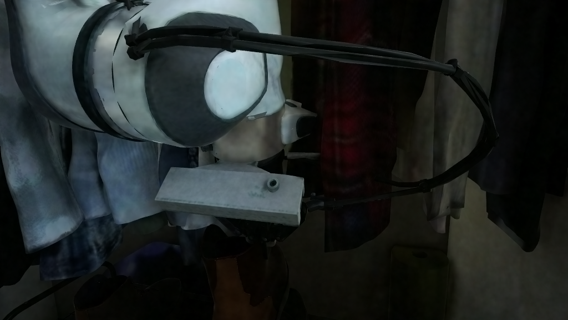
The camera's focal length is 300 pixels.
Operator: Along the viewing direction, how far away is the rolled mat at <428, 293> (centimeters)? Use a full sentence.
Robot: Relative to the camera, the rolled mat at <428, 293> sits at a depth of 74.2 centimetres.
Operator: 67 centimetres — is the spot at pixel <208, 183> closer than that to the camera? Yes or no?
Robot: yes
Operator: How far does the camera sit from the spot at pixel <156, 274> (centimeters)? Answer in a sentence.
Robot: The camera's distance to the spot at pixel <156, 274> comes out to 89.6 centimetres.
Operator: What is the depth value of the spot at pixel <480, 45> (centimeters)? Use a full sentence.
Robot: Relative to the camera, the spot at pixel <480, 45> sits at a depth of 32.4 centimetres.
Operator: Depth reading at the spot at pixel <481, 300> (centimeters)? Use a full sentence.
Robot: The photo places the spot at pixel <481, 300> at a depth of 55.3 centimetres.
Operator: What's the spatial distance between the spot at pixel <480, 45> and the rolled mat at <428, 293> (centimeters)? Reply in plain English.
Robot: Straight-line distance, the spot at pixel <480, 45> to the rolled mat at <428, 293>: 63.6 centimetres.
Operator: Can you tell me whether the spot at pixel <47, 308> or the spot at pixel <28, 192> is closer to the camera? Use a full sentence.
Robot: Of the two, the spot at pixel <47, 308> and the spot at pixel <28, 192>, the one nearest the camera is the spot at pixel <28, 192>.
